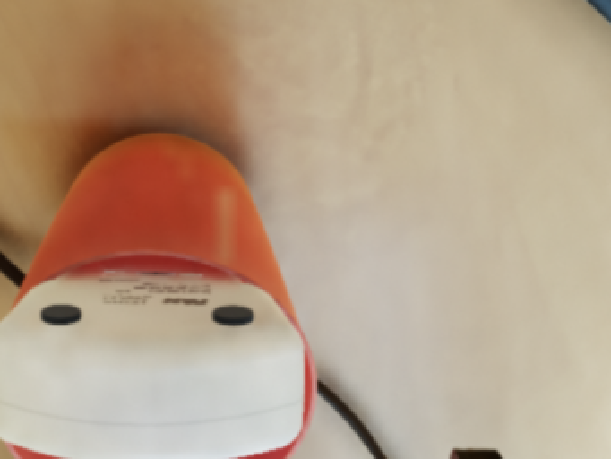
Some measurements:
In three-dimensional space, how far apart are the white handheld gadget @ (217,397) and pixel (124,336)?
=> 21 mm.
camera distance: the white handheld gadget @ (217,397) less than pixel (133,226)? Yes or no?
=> Yes.
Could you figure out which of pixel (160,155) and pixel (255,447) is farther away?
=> Pixel (160,155).
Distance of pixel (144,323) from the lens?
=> 231 mm.
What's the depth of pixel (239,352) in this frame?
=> 226 mm.
